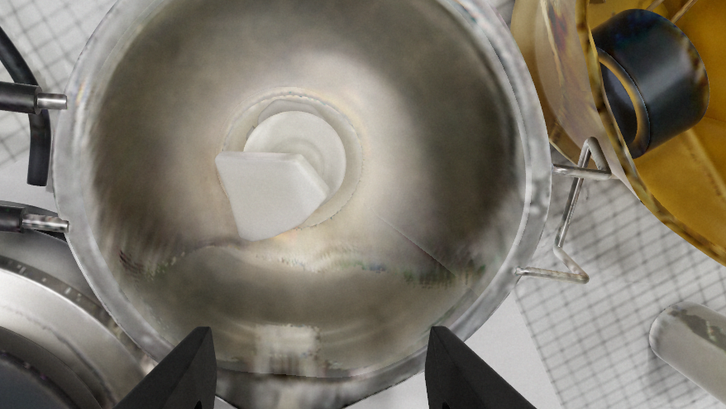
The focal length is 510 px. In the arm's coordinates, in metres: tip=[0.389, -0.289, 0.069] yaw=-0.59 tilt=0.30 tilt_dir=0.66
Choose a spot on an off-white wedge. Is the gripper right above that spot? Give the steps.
Off-white wedge: pixel (277, 189)
Where the gripper would land: (294, 231)
Gap right in the picture ≈ -0.006 m
Gap up in the picture ≈ 0.022 m
Picture right, in the arm's axes = (cos(yaw), sin(yaw)) = (cos(-0.59), sin(-0.59)) = (0.831, -0.556)
Picture up, in the arm's axes = (-sin(yaw), cos(yaw)) = (0.556, 0.831)
Move = gap right * picture right + gap up * picture up = -0.006 * (0.831, -0.556) + 0.022 * (0.556, 0.831) = (0.007, 0.022) m
Goal = tip + move = (0.389, -0.289) + (0.007, 0.022) = (0.396, -0.267) m
Distance to move = sqrt(0.007^2 + 0.022^2) = 0.023 m
Lined up (within 0.02 m)? 0.023 >= 0.02, so no
